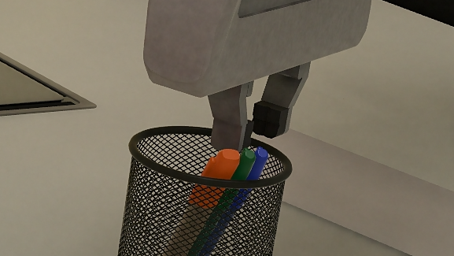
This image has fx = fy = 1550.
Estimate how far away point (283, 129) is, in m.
0.891
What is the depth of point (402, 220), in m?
1.024
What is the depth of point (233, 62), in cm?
79.1
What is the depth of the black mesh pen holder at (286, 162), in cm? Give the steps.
Actual size ≈ 8.3 cm
Edge pixels: (127, 188), (281, 203)
Size in the image = √((281 − 127)² + (203 − 188)²) = 155 px
Distance from the camera = focal length × actual size ÷ size in the image = 1550 × 8.3 ÷ 155 = 83.0 cm
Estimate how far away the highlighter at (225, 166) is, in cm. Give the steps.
Actual size ≈ 1.5 cm
Edge pixels: (210, 158), (234, 171)
Size in the image = √((234 − 210)² + (171 − 158)²) = 27 px
Distance from the camera = focal length × actual size ÷ size in the image = 1550 × 1.5 ÷ 27 = 86.1 cm
